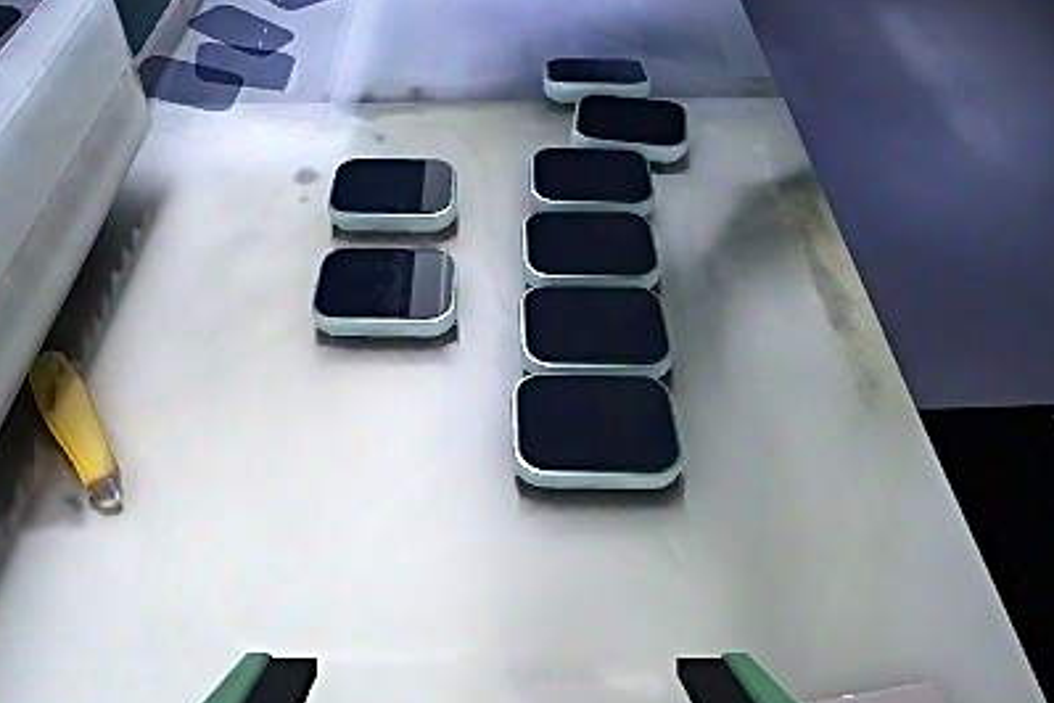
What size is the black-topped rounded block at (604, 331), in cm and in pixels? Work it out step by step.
Physical size ≈ 4.8 cm
Edge pixels: (518, 331), (670, 331)
Apparent size = 670 − 518 = 152 px
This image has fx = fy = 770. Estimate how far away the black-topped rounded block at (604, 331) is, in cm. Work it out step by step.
Depth = focal length × physical size ÷ apparent size = 770 × 4.8 ÷ 152 = 24.3 cm
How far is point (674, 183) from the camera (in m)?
0.32
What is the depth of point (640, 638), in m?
0.19
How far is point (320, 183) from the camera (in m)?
0.32
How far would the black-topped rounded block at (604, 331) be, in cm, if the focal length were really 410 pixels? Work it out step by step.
Depth = focal length × physical size ÷ apparent size = 410 × 4.8 ÷ 152 = 12.9 cm
